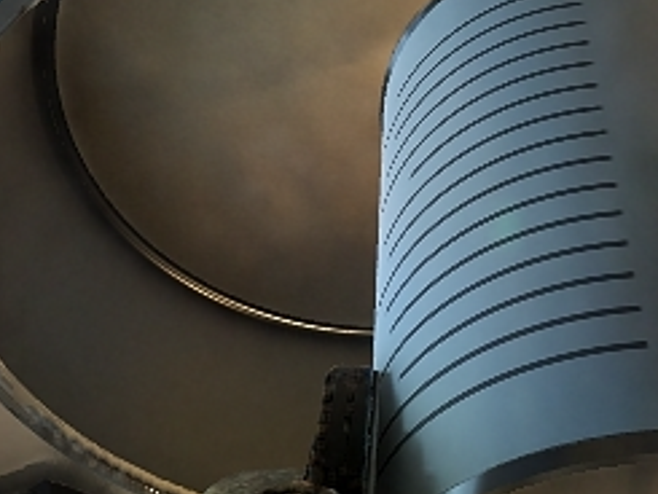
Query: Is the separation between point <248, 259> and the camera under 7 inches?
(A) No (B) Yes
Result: A
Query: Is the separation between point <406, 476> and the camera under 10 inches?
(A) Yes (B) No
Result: A
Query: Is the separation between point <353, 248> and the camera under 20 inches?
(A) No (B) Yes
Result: B
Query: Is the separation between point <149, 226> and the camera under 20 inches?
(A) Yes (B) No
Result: A
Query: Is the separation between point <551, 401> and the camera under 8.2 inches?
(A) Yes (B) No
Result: A
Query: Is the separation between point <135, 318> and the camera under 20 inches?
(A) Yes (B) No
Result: A
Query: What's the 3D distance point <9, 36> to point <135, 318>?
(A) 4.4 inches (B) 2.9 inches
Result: A
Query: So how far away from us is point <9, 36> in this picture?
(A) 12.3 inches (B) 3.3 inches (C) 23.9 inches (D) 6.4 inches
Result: A
